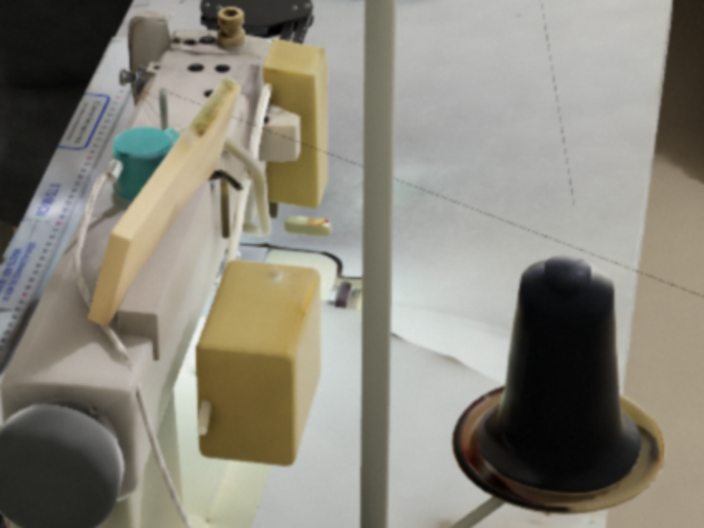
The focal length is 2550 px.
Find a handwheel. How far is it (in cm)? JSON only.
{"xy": [40, 474], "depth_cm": 147.5}
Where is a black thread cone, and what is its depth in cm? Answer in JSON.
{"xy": [552, 442], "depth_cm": 148.8}
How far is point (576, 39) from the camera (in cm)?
229.3
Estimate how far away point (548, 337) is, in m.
1.452
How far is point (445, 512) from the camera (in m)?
1.743
